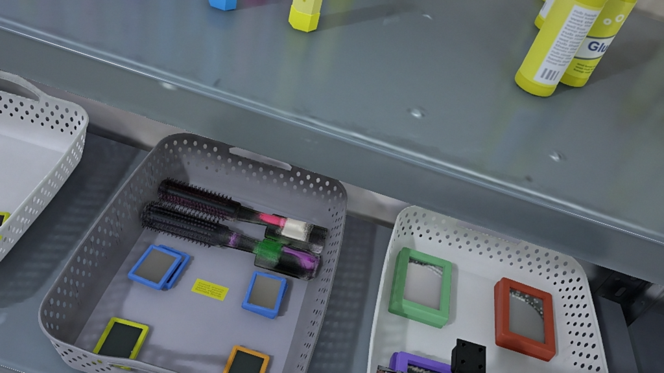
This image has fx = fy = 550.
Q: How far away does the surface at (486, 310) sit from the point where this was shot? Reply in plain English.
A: The surface at (486, 310) has a depth from the camera of 72.8 cm.
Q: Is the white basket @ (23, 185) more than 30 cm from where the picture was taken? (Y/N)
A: Y
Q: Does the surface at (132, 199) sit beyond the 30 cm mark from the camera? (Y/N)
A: Y
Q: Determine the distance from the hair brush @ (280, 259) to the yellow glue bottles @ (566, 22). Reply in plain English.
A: The vector from the hair brush @ (280, 259) to the yellow glue bottles @ (566, 22) has a length of 45.3 cm.
